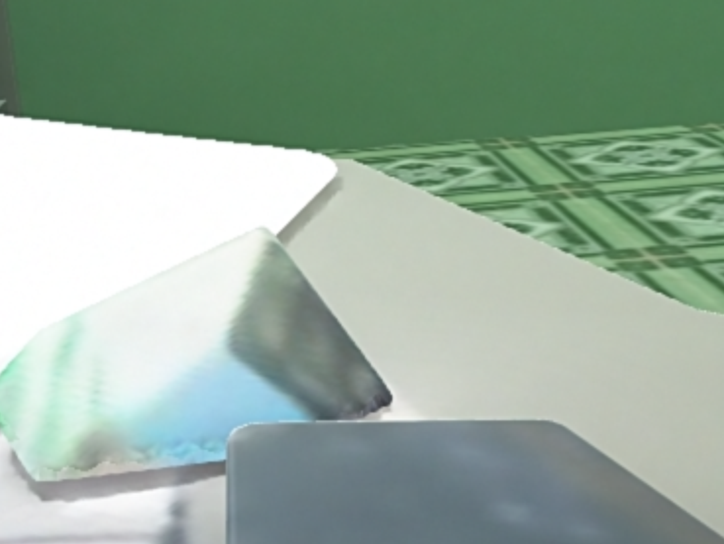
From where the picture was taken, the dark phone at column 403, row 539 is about 0.257m away.
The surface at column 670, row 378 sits 0.398m from the camera.
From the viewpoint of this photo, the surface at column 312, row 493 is 0.278m away.
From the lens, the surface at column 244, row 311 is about 0.420m away.
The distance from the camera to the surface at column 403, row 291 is 0.491m.
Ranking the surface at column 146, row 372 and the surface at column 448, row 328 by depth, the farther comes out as the surface at column 448, row 328.
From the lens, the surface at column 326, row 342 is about 0.403m away.
